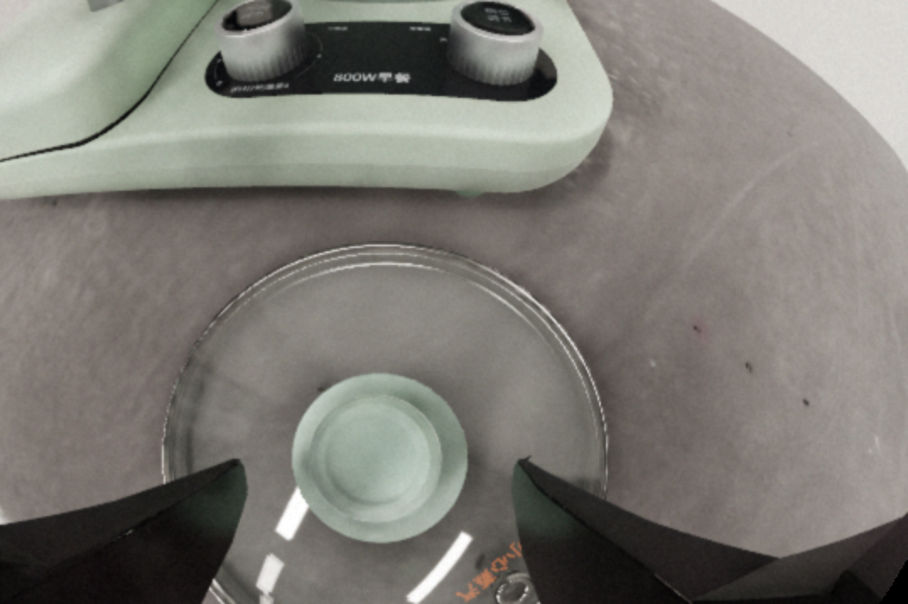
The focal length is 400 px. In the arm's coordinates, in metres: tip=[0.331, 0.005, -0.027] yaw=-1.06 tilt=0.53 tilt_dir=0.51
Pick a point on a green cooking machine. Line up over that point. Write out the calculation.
Green cooking machine: pixel (85, 63)
Where the gripper would land: (379, 484)
Offset right in the picture ≈ -0.104 m
Offset up in the picture ≈ 0.117 m
Picture right, in the arm's axes = (cos(yaw), sin(yaw)) = (cos(-1.06), sin(-1.06)) = (0.489, -0.872)
Picture up, in the arm's axes = (-sin(yaw), cos(yaw)) = (0.872, 0.489)
Move = offset right * picture right + offset up * picture up = -0.104 * (0.489, -0.872) + 0.117 * (0.872, 0.489) = (0.051, 0.148) m
Target = tip + move = (0.331, 0.005) + (0.051, 0.148) = (0.382, 0.153) m
Distance to move = sqrt(0.051^2 + 0.148^2) = 0.157 m
Lined up before the move (within 0.02 m)? 0.157 >= 0.02, so no
